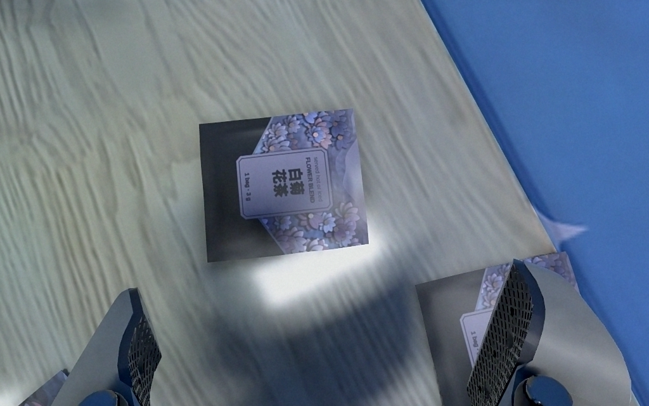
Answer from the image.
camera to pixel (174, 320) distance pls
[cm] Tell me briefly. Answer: Roughly 19.4 cm from the viewpoint.
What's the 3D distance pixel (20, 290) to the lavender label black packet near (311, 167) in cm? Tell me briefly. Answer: About 17.0 cm apart.
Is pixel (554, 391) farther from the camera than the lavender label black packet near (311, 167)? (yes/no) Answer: No
